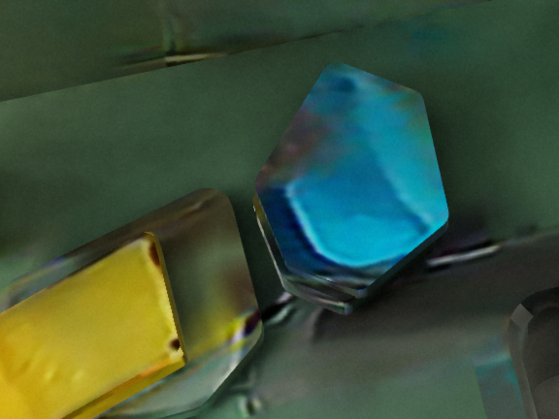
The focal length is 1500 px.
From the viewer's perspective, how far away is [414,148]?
0.812 meters

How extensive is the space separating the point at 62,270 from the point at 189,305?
0.245ft

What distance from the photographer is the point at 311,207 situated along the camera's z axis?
80.7cm

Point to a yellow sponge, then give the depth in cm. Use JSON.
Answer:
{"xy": [97, 327], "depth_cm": 79.2}

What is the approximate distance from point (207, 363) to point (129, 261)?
69 millimetres

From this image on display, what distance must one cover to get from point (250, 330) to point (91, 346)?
0.280 ft

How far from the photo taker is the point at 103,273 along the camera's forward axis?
2.637 ft

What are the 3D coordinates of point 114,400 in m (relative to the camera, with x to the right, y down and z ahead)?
(-0.087, 0.100, 0.787)

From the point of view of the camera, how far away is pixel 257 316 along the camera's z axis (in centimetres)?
81.0

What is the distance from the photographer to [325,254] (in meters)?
0.796

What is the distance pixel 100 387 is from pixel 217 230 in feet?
0.369

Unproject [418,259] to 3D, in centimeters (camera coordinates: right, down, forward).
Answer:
(7.6, 2.7, 82.3)

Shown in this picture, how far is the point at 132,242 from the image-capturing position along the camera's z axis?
80.9cm

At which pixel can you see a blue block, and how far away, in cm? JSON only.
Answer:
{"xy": [367, 195], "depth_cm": 80.5}

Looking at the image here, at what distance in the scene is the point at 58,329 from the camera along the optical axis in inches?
31.25

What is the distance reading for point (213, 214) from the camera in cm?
83.5
